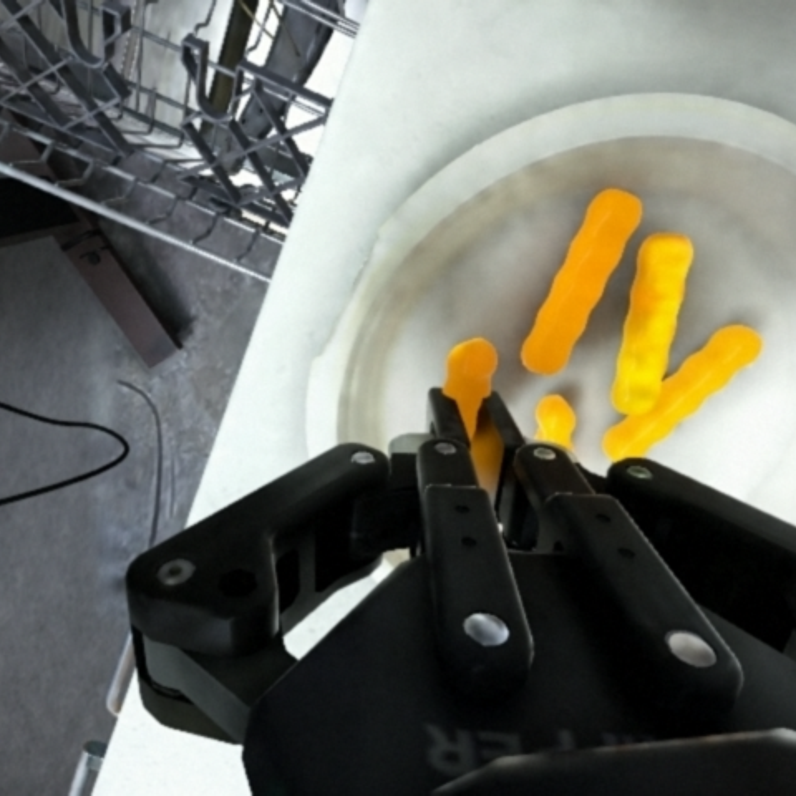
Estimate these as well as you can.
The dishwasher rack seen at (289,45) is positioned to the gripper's left.
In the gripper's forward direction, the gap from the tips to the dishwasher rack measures 34.1cm.
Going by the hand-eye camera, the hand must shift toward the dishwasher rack up.
